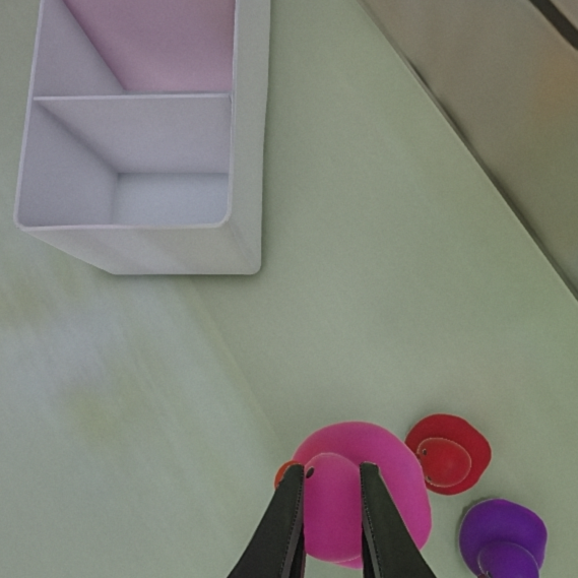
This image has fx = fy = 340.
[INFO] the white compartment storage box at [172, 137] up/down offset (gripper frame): up by 8.4 cm
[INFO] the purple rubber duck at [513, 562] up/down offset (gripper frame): down by 10.8 cm
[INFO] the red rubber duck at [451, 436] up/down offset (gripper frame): down by 7.4 cm
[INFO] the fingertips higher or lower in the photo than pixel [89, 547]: higher
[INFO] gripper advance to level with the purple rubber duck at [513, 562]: 2.6 cm
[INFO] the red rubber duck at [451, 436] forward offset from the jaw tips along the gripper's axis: 8.1 cm
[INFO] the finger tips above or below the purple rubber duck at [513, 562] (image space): above
